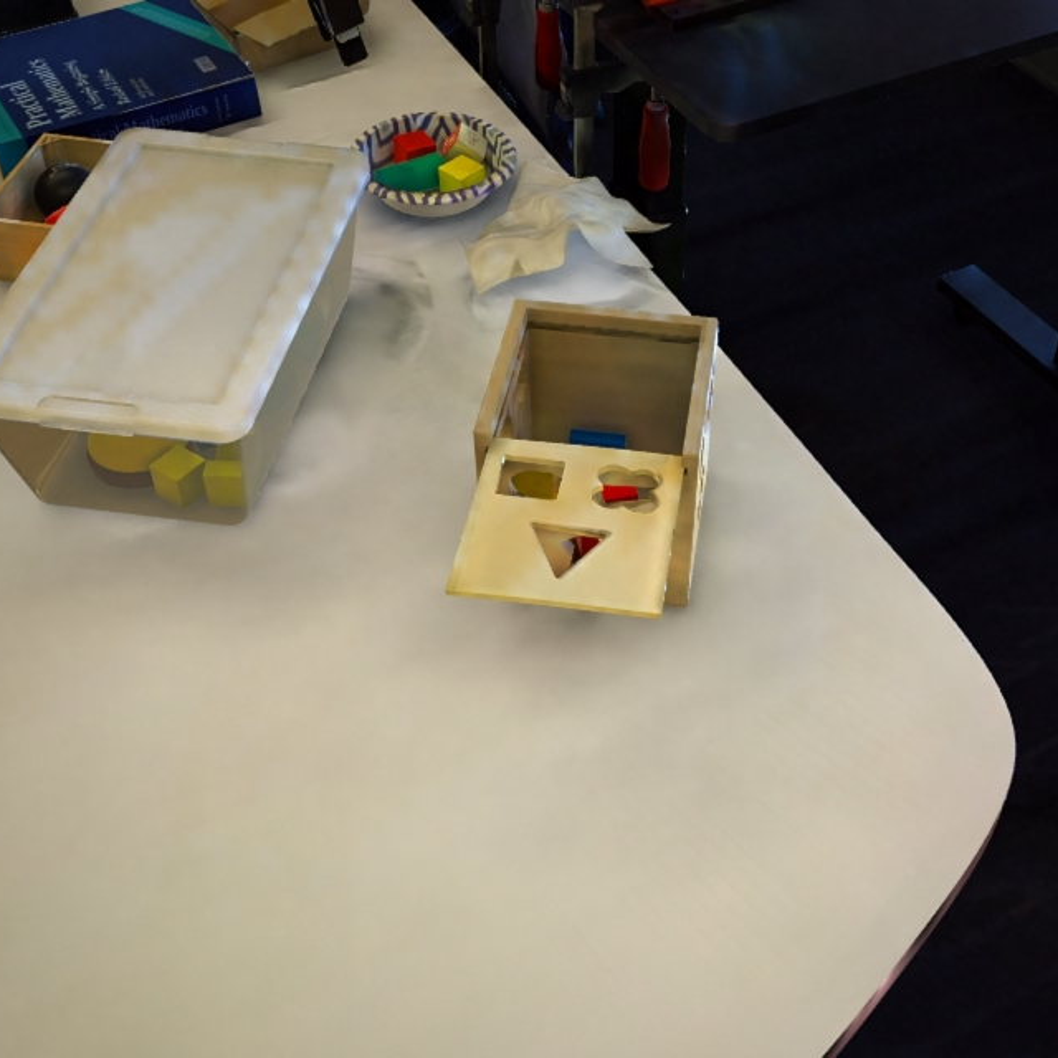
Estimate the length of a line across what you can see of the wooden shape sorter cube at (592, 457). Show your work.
Physical span ≈ 16.0 cm
Opposite edges: (474, 444), (707, 471)
Apparent span = √((707 − 474)² + (471 − 444)²) = 235 px
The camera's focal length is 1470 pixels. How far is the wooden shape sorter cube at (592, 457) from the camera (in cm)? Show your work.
Depth = focal length × physical span / apparent span = 1470 × 16.0 / 235 = 100.1 cm
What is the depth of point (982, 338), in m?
2.44
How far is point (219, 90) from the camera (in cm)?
138.9
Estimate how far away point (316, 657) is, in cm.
97.2
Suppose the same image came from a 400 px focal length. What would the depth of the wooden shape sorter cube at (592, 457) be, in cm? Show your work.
Depth = focal length × physical span / apparent span = 400 × 16.0 / 235 = 27.2 cm
